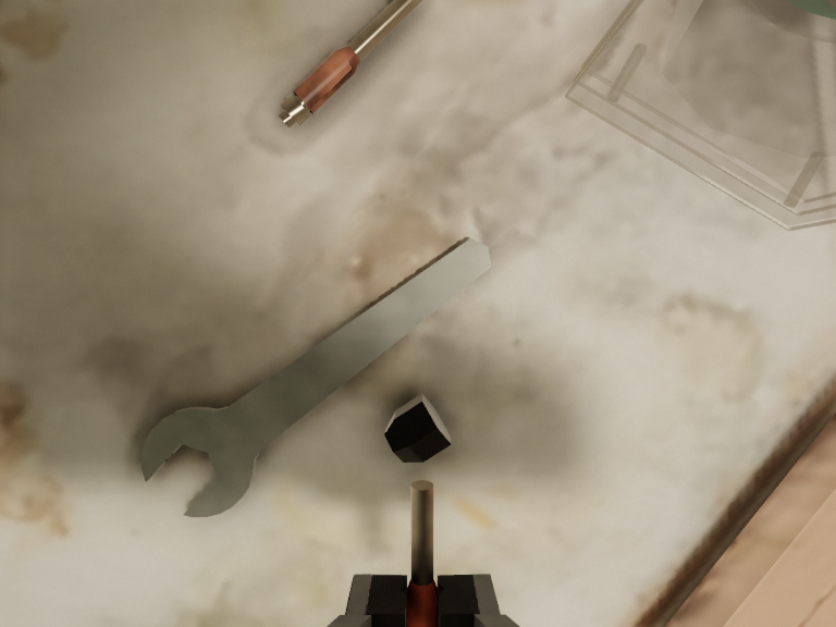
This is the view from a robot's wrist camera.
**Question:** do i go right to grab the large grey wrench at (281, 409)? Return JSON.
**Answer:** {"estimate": false}

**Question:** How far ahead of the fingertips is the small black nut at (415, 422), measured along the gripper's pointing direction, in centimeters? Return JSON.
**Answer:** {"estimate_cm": 2.2}

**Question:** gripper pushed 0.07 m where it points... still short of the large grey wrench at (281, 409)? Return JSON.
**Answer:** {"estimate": false}

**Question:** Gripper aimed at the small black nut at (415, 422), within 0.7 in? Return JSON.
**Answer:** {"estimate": false}

